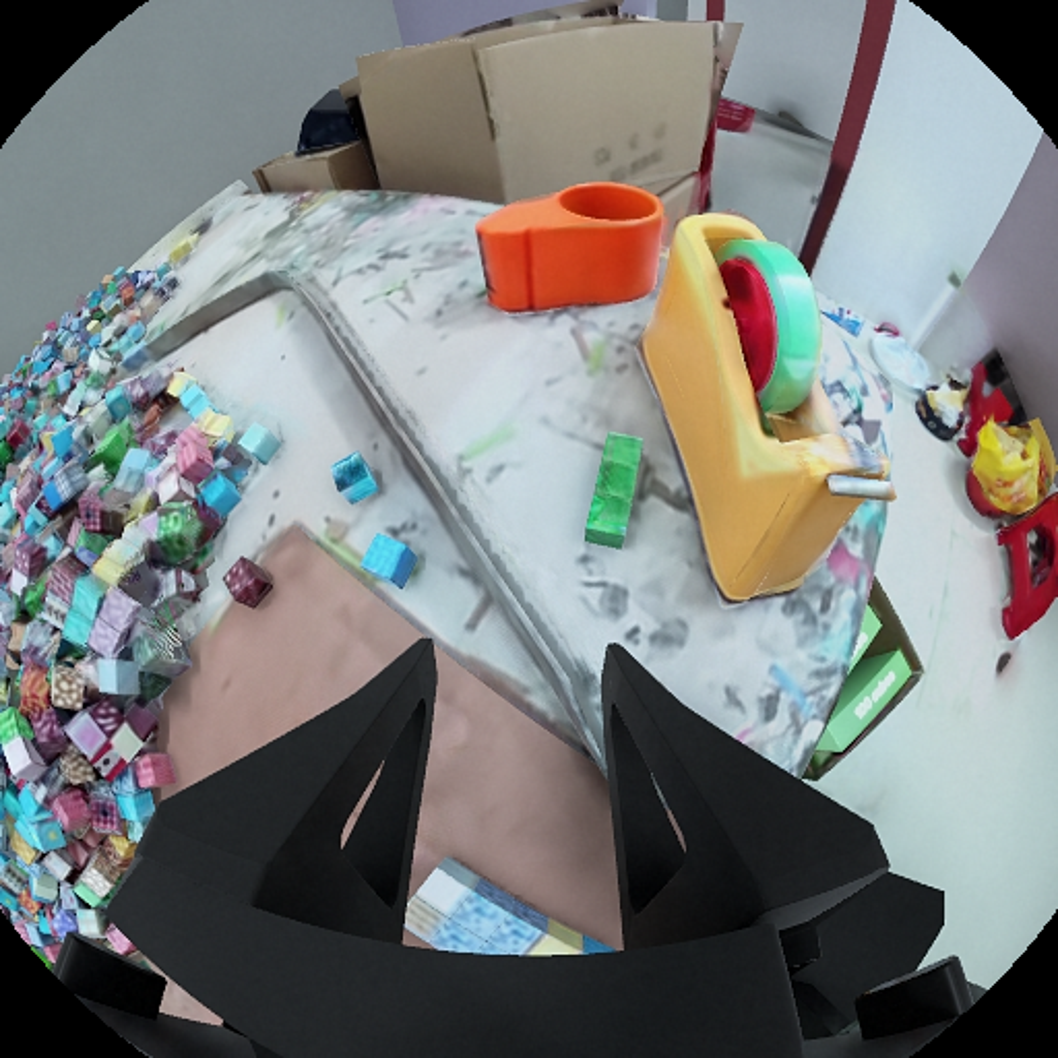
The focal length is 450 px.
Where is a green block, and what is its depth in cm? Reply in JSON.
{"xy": [616, 515], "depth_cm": 22.3}
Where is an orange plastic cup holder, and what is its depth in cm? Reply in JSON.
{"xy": [585, 230], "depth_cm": 25.7}
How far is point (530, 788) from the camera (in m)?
0.190
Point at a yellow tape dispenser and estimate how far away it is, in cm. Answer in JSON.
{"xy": [713, 383], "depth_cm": 20.1}
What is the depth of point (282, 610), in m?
0.235
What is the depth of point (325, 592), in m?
0.237
